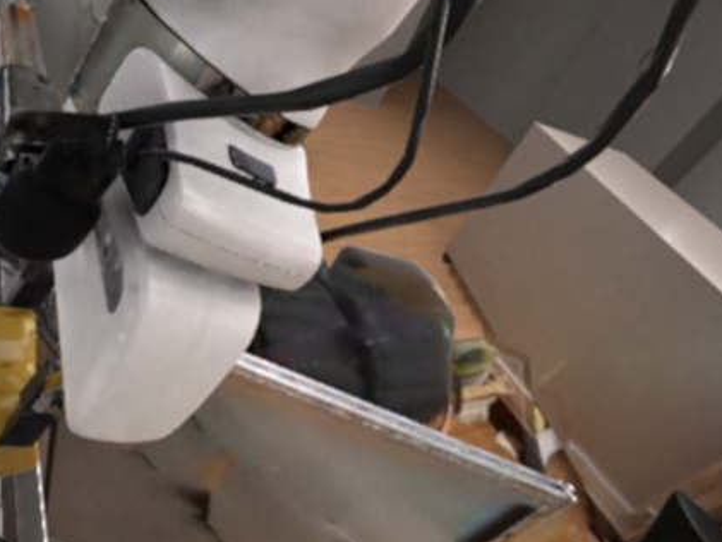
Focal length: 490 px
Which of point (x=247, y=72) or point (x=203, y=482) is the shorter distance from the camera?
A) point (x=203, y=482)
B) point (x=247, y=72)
B
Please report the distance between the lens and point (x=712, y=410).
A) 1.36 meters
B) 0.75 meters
A
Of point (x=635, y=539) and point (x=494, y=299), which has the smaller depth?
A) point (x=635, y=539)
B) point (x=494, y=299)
A
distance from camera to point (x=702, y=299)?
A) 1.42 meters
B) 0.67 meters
A
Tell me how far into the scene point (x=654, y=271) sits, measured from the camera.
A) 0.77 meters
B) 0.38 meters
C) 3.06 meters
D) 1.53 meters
D
